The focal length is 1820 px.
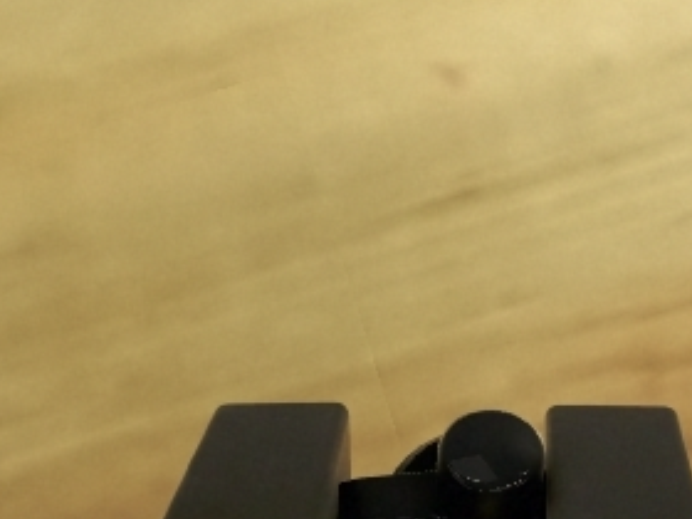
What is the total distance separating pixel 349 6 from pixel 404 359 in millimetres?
50

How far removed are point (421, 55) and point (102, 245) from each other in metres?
0.05

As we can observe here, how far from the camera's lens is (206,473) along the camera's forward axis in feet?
0.30

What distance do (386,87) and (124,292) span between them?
1.74 inches

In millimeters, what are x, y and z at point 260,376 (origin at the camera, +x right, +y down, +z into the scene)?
(-11, 15, 239)

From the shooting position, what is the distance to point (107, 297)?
0.798 ft

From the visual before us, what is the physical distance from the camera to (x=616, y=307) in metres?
0.24

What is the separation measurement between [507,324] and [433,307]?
1.0 cm

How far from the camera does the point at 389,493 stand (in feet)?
0.31

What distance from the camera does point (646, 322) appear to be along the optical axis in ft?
0.78

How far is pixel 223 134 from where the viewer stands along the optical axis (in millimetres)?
247

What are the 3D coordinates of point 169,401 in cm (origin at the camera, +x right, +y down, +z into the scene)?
(-2.3, 1.8, 23.9)

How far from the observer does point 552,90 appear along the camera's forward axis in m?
0.24

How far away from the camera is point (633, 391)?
0.770 ft

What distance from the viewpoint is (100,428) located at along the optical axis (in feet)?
0.79

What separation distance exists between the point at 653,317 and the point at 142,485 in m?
0.07

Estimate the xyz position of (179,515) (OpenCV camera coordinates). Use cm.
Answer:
(-0.8, 1.2, 8.7)
